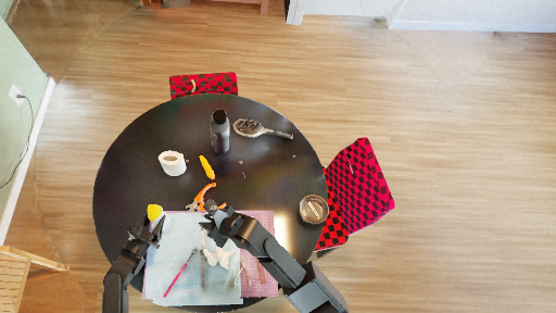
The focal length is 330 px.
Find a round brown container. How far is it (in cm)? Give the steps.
Location: (319, 209)
Edge pixels: (298, 209), (328, 209)
Size in pixels = 328 − 298 = 30 px
Actual size ≈ 11.0 cm
Depth = focal length × actual size / size in pixels = 330 × 11.0 / 30 = 121.0 cm
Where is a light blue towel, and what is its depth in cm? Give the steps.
Location: (163, 264)
Edge pixels: (193, 213), (193, 305)
Size in pixels = 305 − 213 = 92 px
Actual size ≈ 31.2 cm
Depth = focal length × actual size / size in pixels = 330 × 31.2 / 92 = 111.9 cm
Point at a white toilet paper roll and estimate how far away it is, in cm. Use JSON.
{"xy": [175, 159], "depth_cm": 121.6}
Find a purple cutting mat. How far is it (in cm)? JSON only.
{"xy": [255, 280], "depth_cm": 113.0}
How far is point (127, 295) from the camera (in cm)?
97.7
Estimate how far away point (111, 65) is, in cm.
241.3
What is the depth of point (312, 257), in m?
1.93
